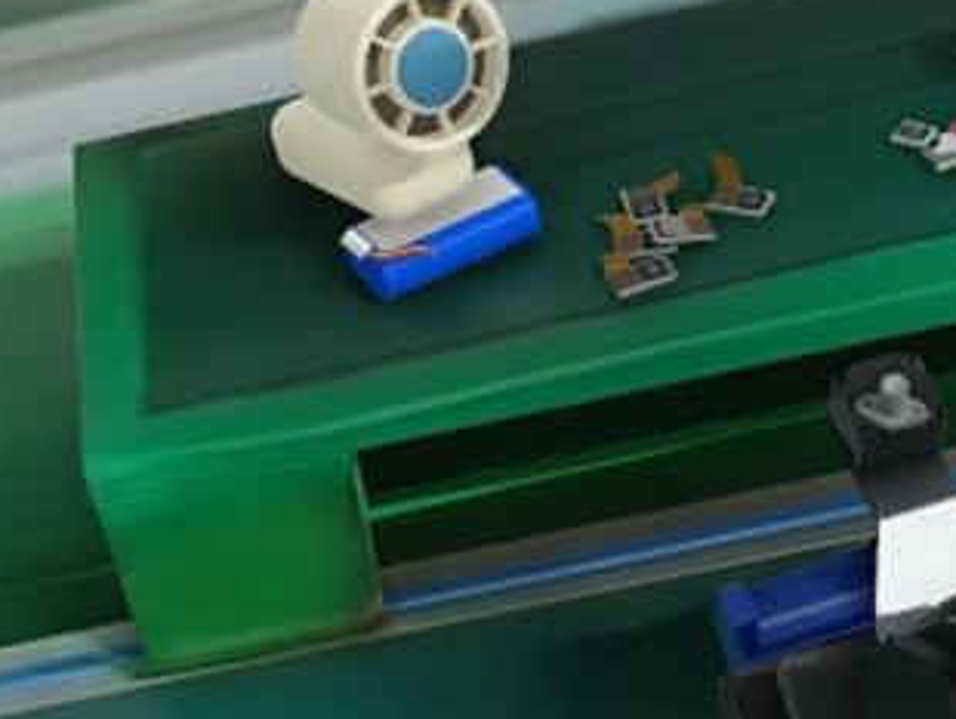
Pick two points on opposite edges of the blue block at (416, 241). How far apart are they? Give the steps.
Actual size: about 7.3 cm
Opposite edges: (355, 269), (529, 192)
Apparent size = sqrt((529 - 355)^2 + (269 - 192)^2) = 190 px
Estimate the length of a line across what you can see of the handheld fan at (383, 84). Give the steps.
Actual size: about 7.7 cm
Opposite edges: (293, 50), (484, 124)
Apparent size = sqrt((484 - 293)^2 + (124 - 50)^2) = 205 px
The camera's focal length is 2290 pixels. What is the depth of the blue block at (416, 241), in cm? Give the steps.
Distance from the camera = focal length * actual size / apparent size = 2290 * 7.3 / 190 = 88.0 cm
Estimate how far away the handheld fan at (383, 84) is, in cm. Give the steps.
Distance from the camera = focal length * actual size / apparent size = 2290 * 7.7 / 205 = 86.0 cm
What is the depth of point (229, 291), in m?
0.902
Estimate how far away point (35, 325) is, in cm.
110.2
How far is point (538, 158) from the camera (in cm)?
92.5
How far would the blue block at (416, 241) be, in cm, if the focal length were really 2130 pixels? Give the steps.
Distance from the camera = focal length * actual size / apparent size = 2130 * 7.3 / 190 = 81.8 cm
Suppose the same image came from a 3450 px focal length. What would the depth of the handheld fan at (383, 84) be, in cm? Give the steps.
Distance from the camera = focal length * actual size / apparent size = 3450 * 7.7 / 205 = 129.6 cm
